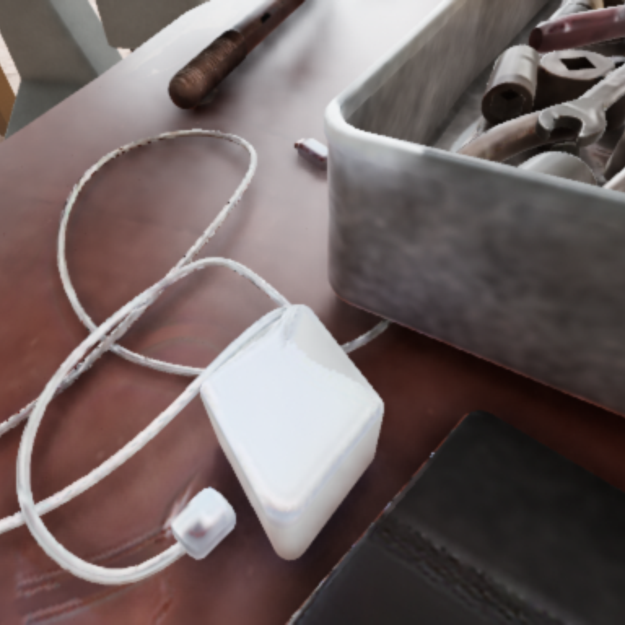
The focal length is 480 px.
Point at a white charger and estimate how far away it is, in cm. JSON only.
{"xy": [275, 414], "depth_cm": 10.3}
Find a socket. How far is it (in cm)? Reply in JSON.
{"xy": [511, 75], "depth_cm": 17.3}
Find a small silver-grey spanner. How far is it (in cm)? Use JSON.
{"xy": [568, 114], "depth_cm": 15.5}
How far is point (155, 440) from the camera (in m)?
0.133
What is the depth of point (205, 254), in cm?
17.8
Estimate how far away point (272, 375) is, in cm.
11.0
